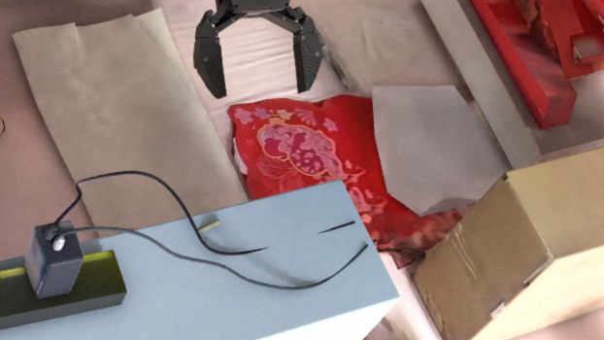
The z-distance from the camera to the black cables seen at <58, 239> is 1.1 meters.
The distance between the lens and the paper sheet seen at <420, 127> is 1.8 meters.
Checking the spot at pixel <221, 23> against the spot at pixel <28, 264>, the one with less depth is the spot at pixel <28, 264>.
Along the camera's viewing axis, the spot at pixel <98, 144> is 1.6 meters out.
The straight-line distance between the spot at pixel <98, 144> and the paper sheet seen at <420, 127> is 0.5 meters.
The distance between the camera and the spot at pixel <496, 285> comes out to 1.5 meters.
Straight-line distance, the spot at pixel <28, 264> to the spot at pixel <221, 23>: 0.5 meters.
